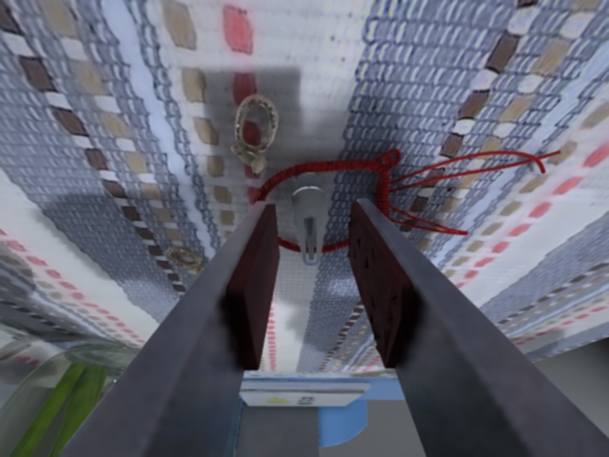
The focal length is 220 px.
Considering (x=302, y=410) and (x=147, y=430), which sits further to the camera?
(x=302, y=410)

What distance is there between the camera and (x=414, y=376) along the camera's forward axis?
36 millimetres

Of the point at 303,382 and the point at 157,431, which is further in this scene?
the point at 303,382

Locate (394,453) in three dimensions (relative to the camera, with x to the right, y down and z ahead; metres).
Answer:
(0.541, 1.354, 1.337)

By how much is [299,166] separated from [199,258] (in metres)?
0.08

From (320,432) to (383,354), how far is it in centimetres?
58.0

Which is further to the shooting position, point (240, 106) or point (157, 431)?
point (240, 106)

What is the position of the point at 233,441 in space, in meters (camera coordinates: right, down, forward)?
(-0.139, 0.416, 0.435)

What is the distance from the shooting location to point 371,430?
140.0 cm

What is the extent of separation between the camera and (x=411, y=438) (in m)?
1.39

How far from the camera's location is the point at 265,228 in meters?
0.06

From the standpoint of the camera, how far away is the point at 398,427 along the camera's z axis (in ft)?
4.68

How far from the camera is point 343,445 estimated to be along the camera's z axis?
1343mm

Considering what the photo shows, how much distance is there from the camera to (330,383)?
356 millimetres

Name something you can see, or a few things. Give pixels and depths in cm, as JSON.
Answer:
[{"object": "red string bracelet", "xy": [382, 179], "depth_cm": 8.2}, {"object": "metallic hair clip", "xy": [315, 197], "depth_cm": 7.4}, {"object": "small gold earring", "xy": [179, 248], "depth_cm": 11.3}]

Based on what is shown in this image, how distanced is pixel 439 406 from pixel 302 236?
2.73 inches

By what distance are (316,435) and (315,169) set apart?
1.900ft

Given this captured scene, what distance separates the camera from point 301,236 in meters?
0.09
